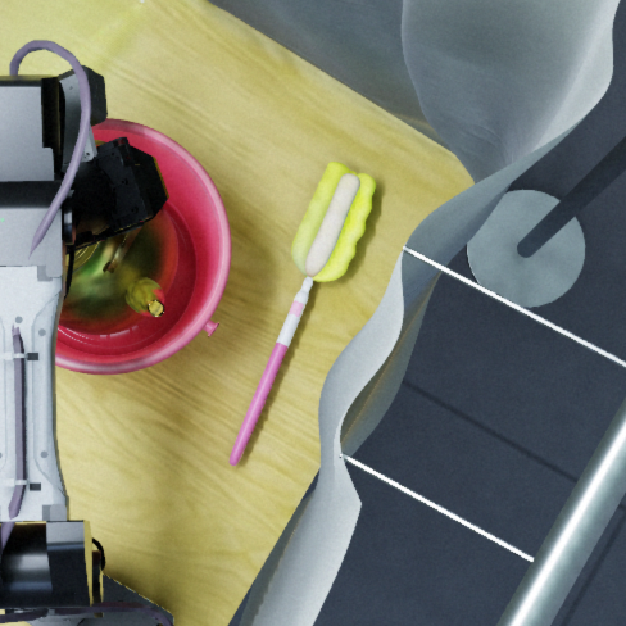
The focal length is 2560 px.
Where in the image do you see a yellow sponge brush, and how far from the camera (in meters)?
(345, 226), 2.240 meters

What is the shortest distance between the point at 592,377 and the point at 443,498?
22.6 cm

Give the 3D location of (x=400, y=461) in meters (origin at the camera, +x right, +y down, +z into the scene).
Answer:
(0.103, 0.174, 3.004)

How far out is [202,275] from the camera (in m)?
2.21

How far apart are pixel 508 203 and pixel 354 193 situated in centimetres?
81.8

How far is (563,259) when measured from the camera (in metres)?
3.02

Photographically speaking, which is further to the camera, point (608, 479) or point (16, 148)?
point (16, 148)

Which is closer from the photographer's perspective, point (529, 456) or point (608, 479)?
point (608, 479)

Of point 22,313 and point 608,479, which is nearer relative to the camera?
point 608,479

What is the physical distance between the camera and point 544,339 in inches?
119.05

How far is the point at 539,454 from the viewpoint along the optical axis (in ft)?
9.88

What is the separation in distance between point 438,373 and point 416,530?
0.19m

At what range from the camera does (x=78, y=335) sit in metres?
2.25

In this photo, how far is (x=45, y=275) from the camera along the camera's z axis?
178.9cm

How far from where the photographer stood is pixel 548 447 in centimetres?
301.2

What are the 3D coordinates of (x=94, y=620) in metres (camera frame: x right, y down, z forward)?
(-0.191, 0.268, 2.219)

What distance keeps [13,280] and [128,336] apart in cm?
47.2

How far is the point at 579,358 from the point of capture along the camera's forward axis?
9.919 ft
